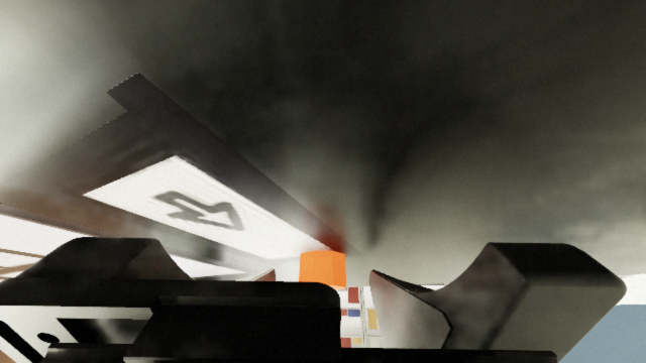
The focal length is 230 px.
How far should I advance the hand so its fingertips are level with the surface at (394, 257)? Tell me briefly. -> Around 9 millimeters forward.
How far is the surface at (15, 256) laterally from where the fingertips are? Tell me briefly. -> 224 millimeters to the left.
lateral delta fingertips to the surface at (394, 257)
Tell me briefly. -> 50 millimeters to the right, approximately.
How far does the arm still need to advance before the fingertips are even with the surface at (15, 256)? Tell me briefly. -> 12 millimeters forward.
